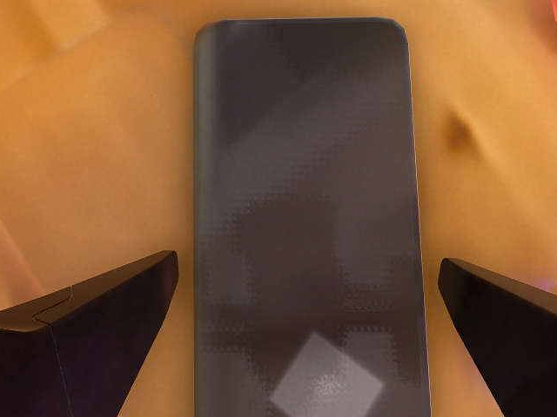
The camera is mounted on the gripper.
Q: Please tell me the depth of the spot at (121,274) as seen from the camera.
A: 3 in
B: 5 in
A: A: 3 in
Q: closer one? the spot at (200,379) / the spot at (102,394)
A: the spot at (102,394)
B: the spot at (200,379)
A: A: the spot at (102,394)
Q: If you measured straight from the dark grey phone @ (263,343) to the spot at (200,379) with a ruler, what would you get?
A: 1 in.
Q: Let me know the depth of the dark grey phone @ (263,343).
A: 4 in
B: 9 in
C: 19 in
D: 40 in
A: A: 4 in
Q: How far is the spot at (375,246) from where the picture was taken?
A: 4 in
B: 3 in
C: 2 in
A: A: 4 in
